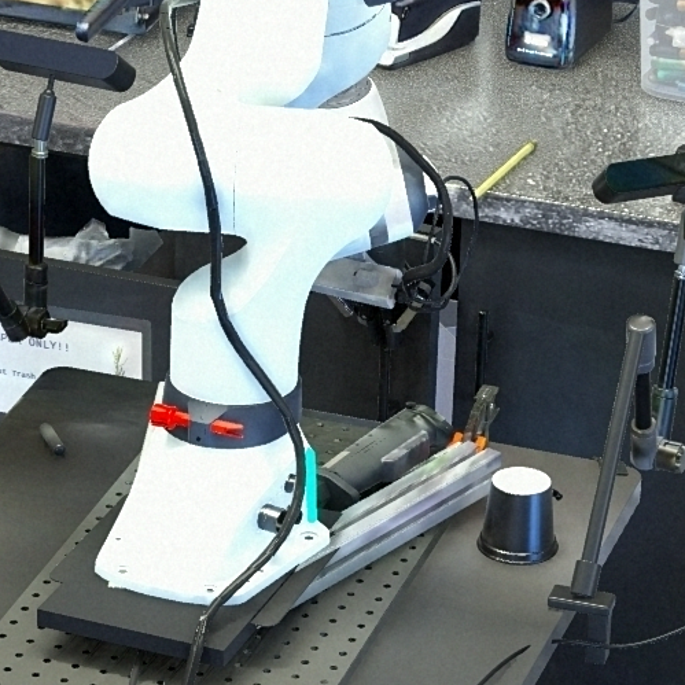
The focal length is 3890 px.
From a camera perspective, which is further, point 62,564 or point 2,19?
point 2,19

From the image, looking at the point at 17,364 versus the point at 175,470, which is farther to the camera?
the point at 17,364

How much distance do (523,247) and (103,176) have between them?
3.083 ft

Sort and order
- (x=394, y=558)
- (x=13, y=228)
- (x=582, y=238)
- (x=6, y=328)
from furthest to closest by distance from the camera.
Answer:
1. (x=13, y=228)
2. (x=582, y=238)
3. (x=6, y=328)
4. (x=394, y=558)

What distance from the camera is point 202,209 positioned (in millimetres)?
3241

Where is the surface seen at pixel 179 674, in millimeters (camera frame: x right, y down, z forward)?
(-137, 278, 3256)

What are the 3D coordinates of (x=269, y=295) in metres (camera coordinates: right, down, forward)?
(-0.061, -0.039, 3.268)

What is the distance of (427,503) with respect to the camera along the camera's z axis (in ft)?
11.42

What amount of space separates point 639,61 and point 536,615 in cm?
119.2

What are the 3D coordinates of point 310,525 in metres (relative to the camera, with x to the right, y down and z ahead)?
(-0.028, 0.159, 3.396)

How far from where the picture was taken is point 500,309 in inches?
162.92

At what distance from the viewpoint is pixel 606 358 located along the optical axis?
13.517ft

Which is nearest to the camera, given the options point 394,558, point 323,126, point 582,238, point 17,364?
point 323,126

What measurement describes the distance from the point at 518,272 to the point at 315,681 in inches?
37.59

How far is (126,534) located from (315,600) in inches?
7.23

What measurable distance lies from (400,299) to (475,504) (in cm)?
37.7

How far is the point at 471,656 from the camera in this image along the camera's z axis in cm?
332.5

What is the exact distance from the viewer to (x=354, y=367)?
4177 millimetres

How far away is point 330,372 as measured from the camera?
13.771ft

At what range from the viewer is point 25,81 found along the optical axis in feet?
14.16

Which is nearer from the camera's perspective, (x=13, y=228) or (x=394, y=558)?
(x=394, y=558)

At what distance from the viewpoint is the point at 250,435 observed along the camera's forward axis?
3.31 m

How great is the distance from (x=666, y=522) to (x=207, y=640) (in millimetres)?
1058
